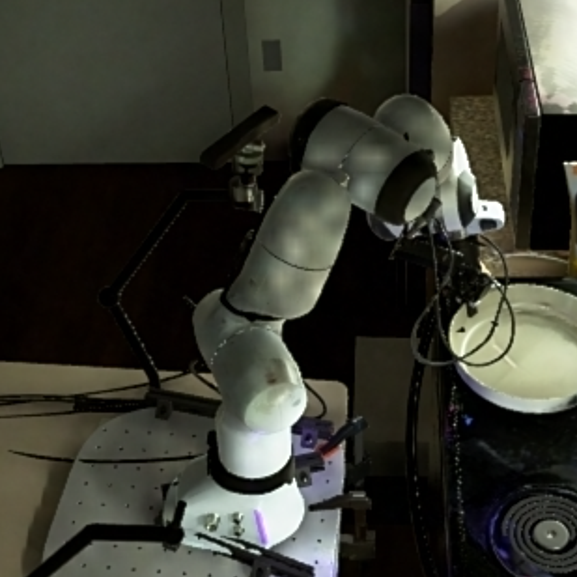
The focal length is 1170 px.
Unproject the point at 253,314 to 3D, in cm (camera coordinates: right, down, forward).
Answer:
(-4.9, 3.6, 163.3)

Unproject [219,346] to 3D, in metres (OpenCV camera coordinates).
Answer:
(-0.096, 0.080, 1.638)

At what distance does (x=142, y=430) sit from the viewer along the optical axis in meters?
2.049

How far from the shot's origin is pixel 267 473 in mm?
1754

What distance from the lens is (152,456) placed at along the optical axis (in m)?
2.002

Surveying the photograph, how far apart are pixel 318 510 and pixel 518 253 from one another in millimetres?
820

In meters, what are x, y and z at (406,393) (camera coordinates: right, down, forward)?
(0.313, 0.277, 3.124)

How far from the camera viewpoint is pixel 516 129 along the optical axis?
2.374m

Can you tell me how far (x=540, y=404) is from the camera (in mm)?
1961

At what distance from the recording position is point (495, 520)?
185.9cm

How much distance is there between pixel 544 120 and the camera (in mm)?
2222

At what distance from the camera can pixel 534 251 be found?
244.5 centimetres

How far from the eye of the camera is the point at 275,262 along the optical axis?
60.52 inches
